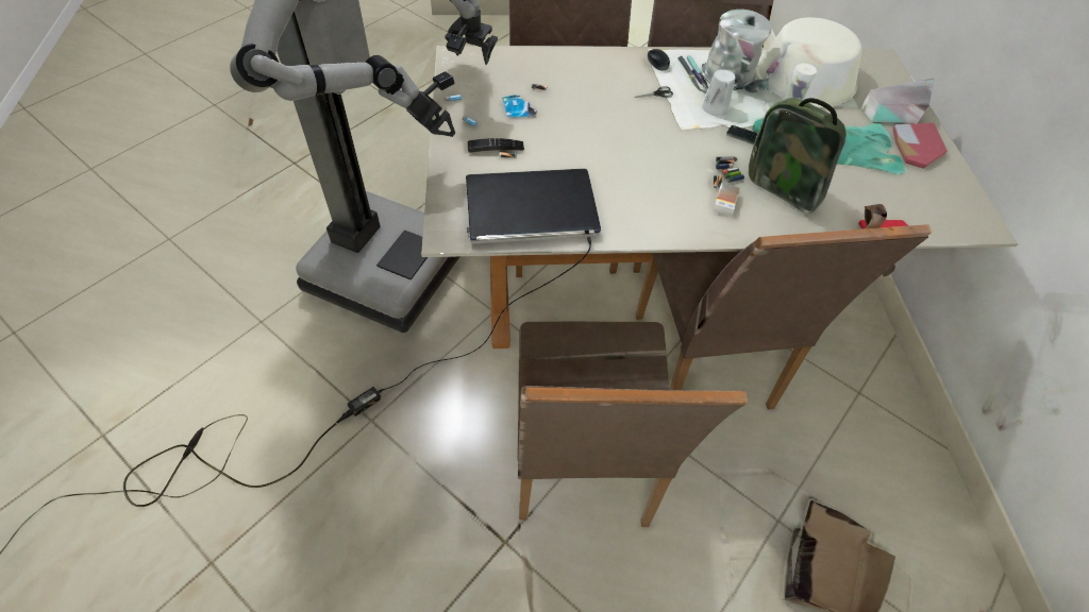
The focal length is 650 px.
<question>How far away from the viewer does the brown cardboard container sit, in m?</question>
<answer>2.00</answer>
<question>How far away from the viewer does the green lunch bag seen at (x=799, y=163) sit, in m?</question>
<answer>1.71</answer>
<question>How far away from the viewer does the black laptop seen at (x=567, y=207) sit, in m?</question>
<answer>1.72</answer>
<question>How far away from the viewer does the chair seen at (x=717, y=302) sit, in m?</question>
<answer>1.68</answer>
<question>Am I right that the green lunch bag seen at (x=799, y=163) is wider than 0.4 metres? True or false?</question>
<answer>false</answer>
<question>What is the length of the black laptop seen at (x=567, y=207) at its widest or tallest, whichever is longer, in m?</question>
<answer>0.34</answer>
